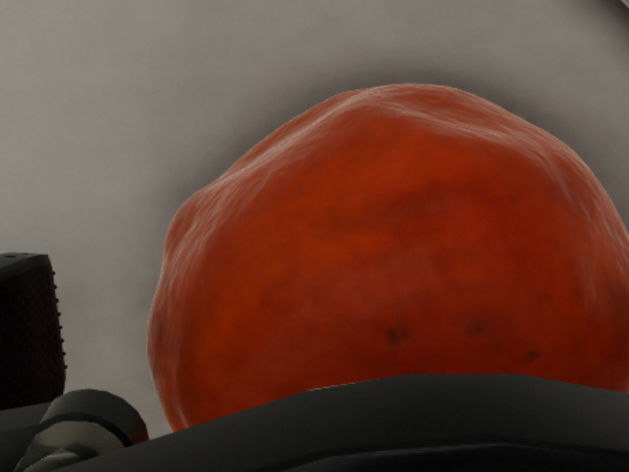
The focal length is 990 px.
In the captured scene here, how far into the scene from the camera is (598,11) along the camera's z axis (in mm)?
157

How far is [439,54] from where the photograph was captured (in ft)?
0.530

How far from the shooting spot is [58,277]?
0.185 meters

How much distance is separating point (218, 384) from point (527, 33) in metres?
0.077

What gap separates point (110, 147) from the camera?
0.565 ft

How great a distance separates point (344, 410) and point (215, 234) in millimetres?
83

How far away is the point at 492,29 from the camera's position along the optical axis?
6.27 inches

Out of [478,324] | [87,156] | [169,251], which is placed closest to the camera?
[478,324]

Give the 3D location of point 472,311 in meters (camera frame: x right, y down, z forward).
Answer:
(0.019, 0.009, 0.119)

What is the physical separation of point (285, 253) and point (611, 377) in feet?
0.148

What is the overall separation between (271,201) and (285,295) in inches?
0.53

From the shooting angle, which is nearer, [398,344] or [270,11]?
[398,344]

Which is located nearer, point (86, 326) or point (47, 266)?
point (47, 266)

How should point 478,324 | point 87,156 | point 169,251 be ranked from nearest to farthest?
1. point 478,324
2. point 169,251
3. point 87,156

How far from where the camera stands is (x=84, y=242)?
181mm

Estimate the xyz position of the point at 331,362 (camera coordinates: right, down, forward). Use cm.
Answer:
(0.2, 1.5, 12.1)

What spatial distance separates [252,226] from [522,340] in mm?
36

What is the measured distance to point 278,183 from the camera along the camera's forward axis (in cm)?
12.9

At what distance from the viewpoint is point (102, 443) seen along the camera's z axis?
0.062 meters

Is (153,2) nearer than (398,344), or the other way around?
(398,344)

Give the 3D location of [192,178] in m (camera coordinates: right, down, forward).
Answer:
(-0.021, -0.010, 0.174)

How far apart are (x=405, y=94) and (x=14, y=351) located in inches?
2.51

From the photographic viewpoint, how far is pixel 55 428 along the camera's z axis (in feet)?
0.205
